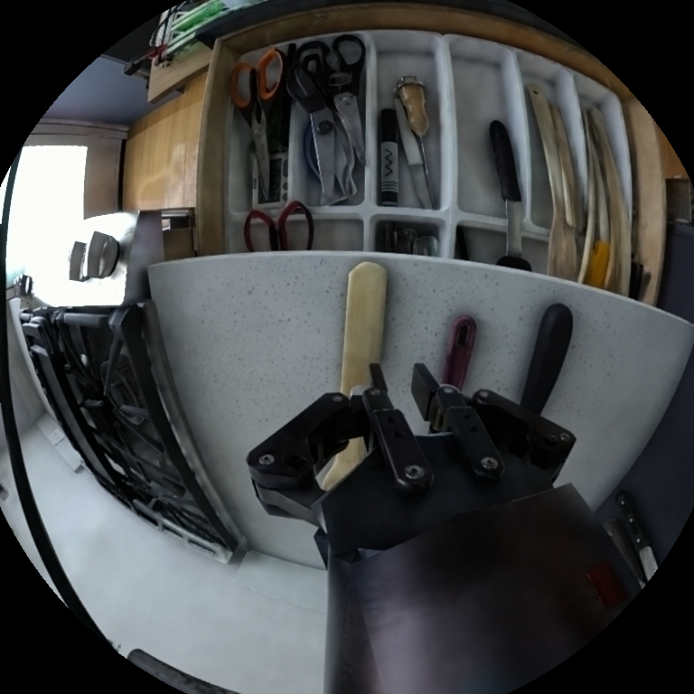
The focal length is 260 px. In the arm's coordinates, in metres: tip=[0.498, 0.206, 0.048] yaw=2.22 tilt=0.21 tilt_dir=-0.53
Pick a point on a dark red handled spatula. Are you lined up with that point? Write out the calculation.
Dark red handled spatula: pixel (457, 363)
Spot straight below the gripper: (396, 353)
Offset right in the image ≈ 0.048 m
Offset up in the image ≈ -0.001 m
Image right, in the arm's axes = (cos(yaw), sin(yaw)) = (cos(2.22), sin(2.22)) = (-0.605, 0.797)
Image up, in the arm's axes = (-sin(yaw), cos(yaw)) = (-0.797, -0.605)
Move = offset right × image right + offset up × image up = 0.048 × (-0.605, 0.797) + (-0.001) × (-0.797, -0.605) = (-0.028, 0.039) m
New position = tip + move = (0.498, 0.206) + (-0.028, 0.039) = (0.470, 0.245) m
Length of the move = √((-0.028)² + 0.039²) = 0.048 m
Lined up (within 0.02 m)? 0.048 ≥ 0.02, so no
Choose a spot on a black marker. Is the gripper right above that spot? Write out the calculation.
Black marker: pixel (391, 193)
Spot straight below the gripper: (396, 353)
Offset right in the image ≈ -0.014 m
Offset up in the image ≈ 0.144 m
Image right, in the arm's axes = (cos(yaw), sin(yaw)) = (cos(2.22), sin(2.22)) = (-0.605, 0.797)
Image up, in the arm's axes = (-sin(yaw), cos(yaw)) = (-0.797, -0.605)
Move = offset right × image right + offset up × image up = -0.014 × (-0.605, 0.797) + 0.144 × (-0.797, -0.605) = (-0.106, -0.098) m
New position = tip + move = (0.498, 0.206) + (-0.106, -0.098) = (0.392, 0.108) m
Length of the move = √((-0.106)² + (-0.098)²) = 0.144 m
Lined up (within 0.02 m)? 0.144 ≥ 0.02, so no
